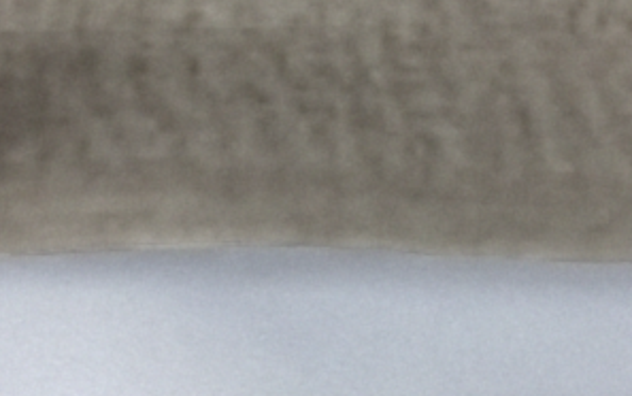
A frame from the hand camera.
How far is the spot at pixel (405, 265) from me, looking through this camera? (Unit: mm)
253 millimeters
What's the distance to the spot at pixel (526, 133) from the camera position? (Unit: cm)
21.2 centimeters
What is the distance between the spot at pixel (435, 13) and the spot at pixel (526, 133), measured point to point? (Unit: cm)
2.5 centimeters
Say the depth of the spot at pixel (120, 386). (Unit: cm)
27.0 centimeters
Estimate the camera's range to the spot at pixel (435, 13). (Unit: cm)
21.8 centimeters
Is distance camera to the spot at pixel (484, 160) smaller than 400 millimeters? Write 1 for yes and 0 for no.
1
